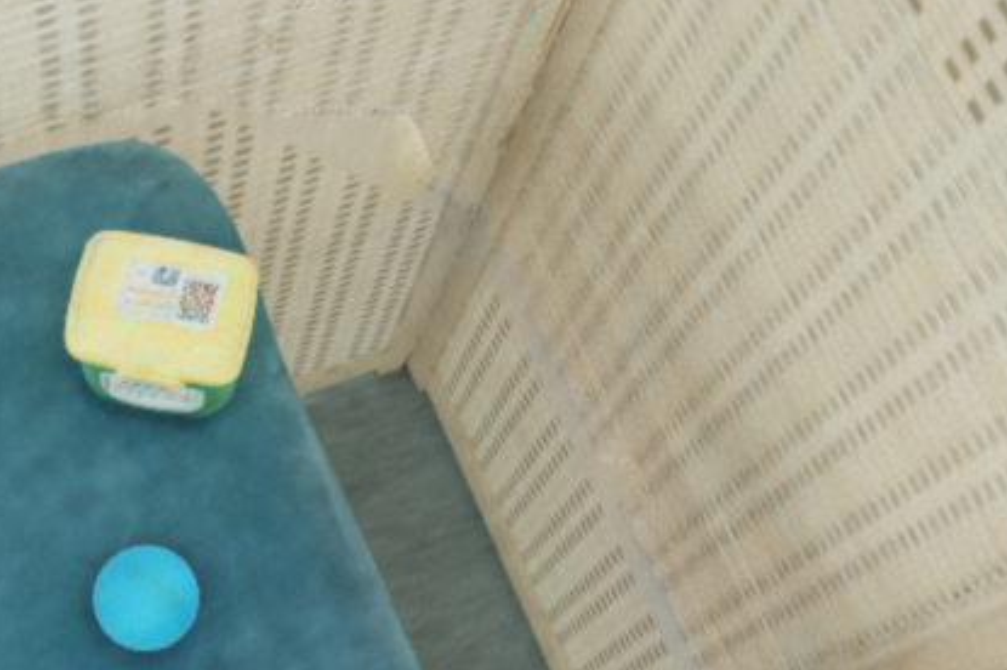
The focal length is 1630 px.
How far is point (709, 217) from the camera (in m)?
1.001
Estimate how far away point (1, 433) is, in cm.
84.2
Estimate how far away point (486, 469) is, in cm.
155.9
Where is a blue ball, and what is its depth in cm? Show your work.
Pixel: (139, 610)
Edge pixels: (146, 546), (146, 650)
Span in the image = 650 − 546 = 104 px
Real span ≈ 5.0 cm
Depth = focal length × real span ÷ span in the image = 1630 × 5.0 ÷ 104 = 78.4 cm
